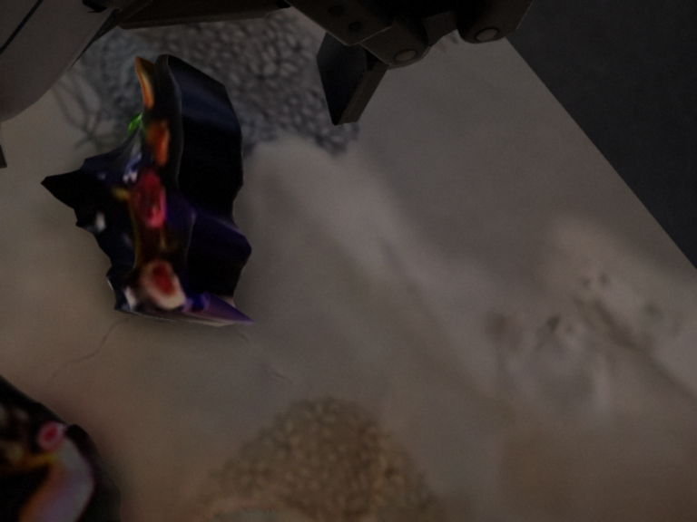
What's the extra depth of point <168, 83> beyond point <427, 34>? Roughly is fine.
9 centimetres
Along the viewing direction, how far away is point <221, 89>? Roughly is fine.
31 centimetres
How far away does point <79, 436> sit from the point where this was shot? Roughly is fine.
29 centimetres
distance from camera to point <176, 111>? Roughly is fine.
30 centimetres
